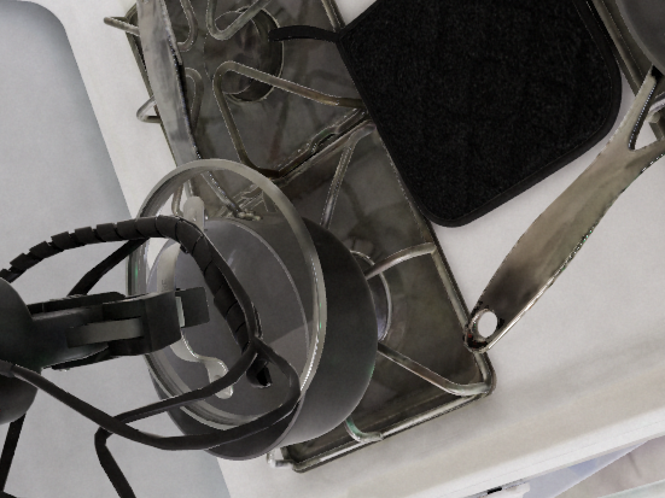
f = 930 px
Q: 40 cm — is the black pot holder located at (451, 34) closer than that to the camera? True or false?
A: False.
Q: If I'm looking through this camera, how far away is the spot at (424, 298) in cm? Just the number.
A: 69.4
Q: In this picture, how far from the camera is the spot at (162, 394) in cm? Just the number.
A: 68.1
Q: Could you work out the distance between the spot at (424, 298) and the black pot holder located at (451, 34) in cm? Just the number.
A: 19.3
Q: So how far away from us is the spot at (599, 176) in this picture in cm? Just the number.
A: 47.1
Q: What is the true 3D distance from the spot at (366, 39) to the spot at (12, 39) in cm? Just the number.
A: 41.0
Q: How much farther into the scene does the spot at (267, 472) lie than the spot at (366, 39) in cm? Just the number.
A: 11.6
Q: How far away from the viewer does the spot at (12, 39) sit in cm? Just the number.
A: 90.3
